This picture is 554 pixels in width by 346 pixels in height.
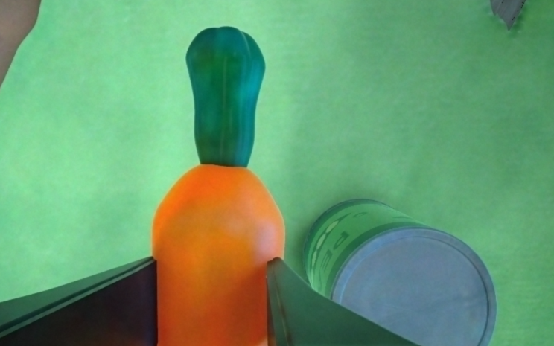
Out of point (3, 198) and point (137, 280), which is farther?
point (3, 198)

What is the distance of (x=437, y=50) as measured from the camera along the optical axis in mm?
180

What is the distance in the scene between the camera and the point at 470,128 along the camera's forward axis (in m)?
0.183

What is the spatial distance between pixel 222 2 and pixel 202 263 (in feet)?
0.375

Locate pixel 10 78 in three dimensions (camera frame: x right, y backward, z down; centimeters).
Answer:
(-9.5, -17.1, -3.4)

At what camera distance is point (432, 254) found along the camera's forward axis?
0.123 m

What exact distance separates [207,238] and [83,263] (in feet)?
0.347

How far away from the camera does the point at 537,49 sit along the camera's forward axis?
7.18 inches

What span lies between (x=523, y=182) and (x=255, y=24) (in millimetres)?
119

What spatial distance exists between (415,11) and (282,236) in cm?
11.7

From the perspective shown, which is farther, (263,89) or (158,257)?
(263,89)

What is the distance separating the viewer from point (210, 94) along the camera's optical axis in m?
0.101

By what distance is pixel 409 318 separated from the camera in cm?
12.4

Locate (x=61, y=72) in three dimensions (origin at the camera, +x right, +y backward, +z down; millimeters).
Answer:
(-78, -173, -36)

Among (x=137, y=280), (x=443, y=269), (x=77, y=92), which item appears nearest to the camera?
(x=137, y=280)

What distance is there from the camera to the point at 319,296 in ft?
0.203

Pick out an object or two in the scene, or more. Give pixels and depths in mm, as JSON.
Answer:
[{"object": "carrot", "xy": [223, 244], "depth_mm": 92}]

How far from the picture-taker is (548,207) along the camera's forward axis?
0.187 m
